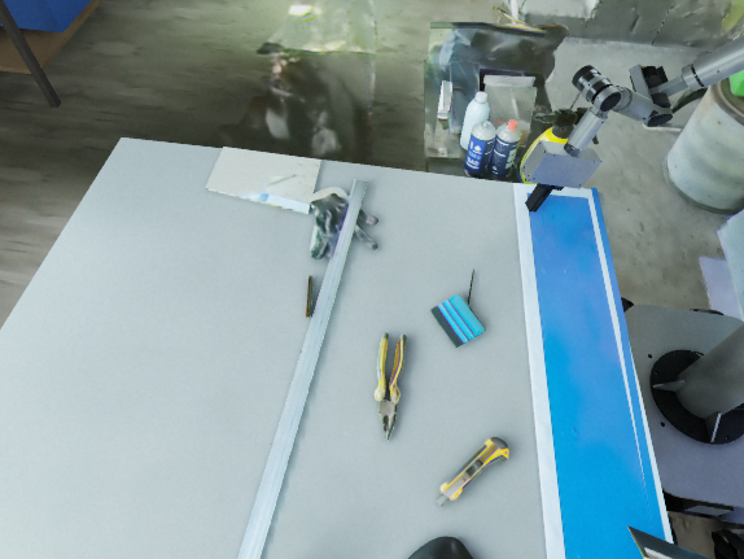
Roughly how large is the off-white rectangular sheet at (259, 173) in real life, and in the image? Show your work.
True size ≈ 26.1 cm
Edges: (215, 163), (314, 187)
Apparent size = √((314 − 215)² + (187 − 163)²) = 102 px
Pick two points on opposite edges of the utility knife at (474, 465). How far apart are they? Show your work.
True size ≈ 14.0 cm
Edges: (440, 491), (506, 442)
Apparent size = √((506 − 440)² + (491 − 442)²) = 82 px
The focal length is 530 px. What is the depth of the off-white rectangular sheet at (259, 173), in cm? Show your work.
Depth = focal length × true size ÷ apparent size = 530 × 26.1 ÷ 102 = 135.6 cm
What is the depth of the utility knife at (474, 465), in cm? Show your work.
Depth = focal length × true size ÷ apparent size = 530 × 14.0 ÷ 82 = 90.5 cm
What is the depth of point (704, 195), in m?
2.177
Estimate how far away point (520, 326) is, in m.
1.066
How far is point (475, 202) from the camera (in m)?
1.262
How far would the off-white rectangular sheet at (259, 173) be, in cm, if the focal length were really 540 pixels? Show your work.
Depth = focal length × true size ÷ apparent size = 540 × 26.1 ÷ 102 = 138.2 cm
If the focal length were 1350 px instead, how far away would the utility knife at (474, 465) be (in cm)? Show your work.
Depth = focal length × true size ÷ apparent size = 1350 × 14.0 ÷ 82 = 230.5 cm
